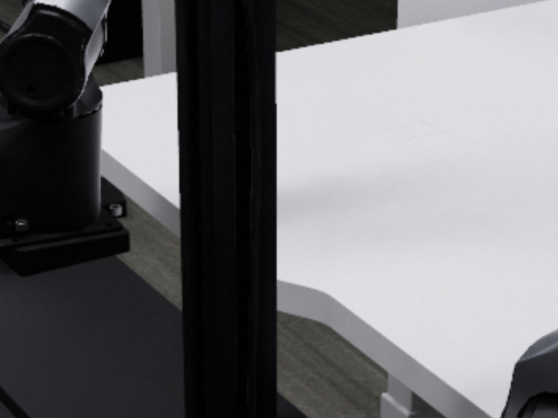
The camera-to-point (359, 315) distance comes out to 4.4 ft.
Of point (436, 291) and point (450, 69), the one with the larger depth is point (450, 69).
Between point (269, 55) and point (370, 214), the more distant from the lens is point (370, 214).
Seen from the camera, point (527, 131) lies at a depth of 5.3 ft.
